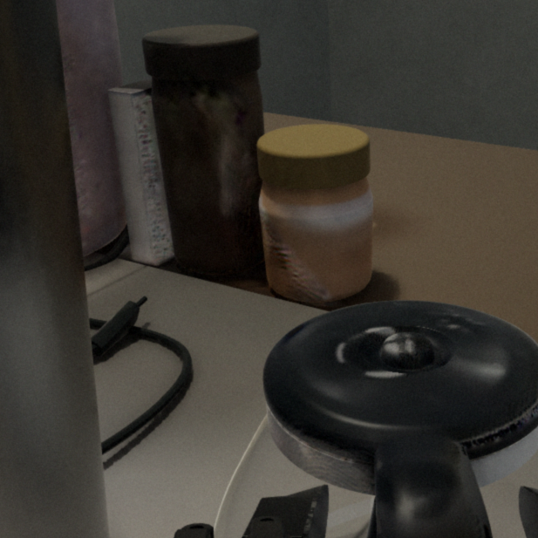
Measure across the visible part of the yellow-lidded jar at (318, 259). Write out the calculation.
Physical size ≈ 8.3 cm
Opposite edges: (315, 189), (320, 302)
Size in the image = √((320 − 315)² + (302 − 189)²) = 113 px
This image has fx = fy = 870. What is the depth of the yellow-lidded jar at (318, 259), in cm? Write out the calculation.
Distance from the camera = focal length × physical size ÷ size in the image = 870 × 8.3 ÷ 113 = 63.9 cm
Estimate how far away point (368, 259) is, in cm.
64.1
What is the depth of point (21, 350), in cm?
28.3
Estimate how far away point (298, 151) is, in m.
0.58
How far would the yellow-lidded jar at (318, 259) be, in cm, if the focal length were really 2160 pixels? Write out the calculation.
Distance from the camera = focal length × physical size ÷ size in the image = 2160 × 8.3 ÷ 113 = 158.7 cm
